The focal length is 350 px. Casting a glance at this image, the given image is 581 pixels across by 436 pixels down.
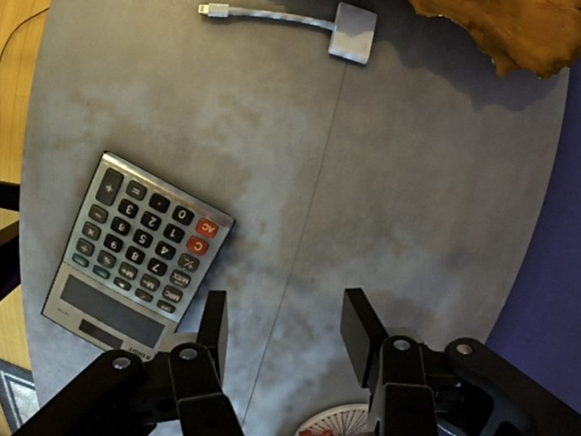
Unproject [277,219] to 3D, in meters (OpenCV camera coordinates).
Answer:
(-0.009, 0.001, 0.240)

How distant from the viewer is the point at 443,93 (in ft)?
0.750

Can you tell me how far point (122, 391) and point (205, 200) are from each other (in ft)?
0.553

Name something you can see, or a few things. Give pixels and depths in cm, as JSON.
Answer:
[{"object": "grey calculator", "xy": [159, 251], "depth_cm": 21.8}, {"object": "white cable adapter", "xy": [359, 40], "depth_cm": 20.3}]

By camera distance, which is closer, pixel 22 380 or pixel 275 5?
pixel 275 5

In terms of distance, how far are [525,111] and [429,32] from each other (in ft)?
0.368

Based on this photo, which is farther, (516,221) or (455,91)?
(516,221)

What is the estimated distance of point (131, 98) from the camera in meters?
0.204

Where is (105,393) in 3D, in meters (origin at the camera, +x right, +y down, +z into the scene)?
(-0.043, 0.043, 0.067)

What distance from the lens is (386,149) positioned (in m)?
0.235

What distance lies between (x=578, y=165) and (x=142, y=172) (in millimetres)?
369

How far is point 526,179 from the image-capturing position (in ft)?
0.848

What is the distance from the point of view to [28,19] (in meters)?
0.734

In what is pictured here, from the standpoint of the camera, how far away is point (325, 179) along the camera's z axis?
236 mm

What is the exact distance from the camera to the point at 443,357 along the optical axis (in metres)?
0.090

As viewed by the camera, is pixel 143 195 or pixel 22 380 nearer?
pixel 143 195

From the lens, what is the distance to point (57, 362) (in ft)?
0.835

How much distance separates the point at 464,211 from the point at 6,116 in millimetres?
1245
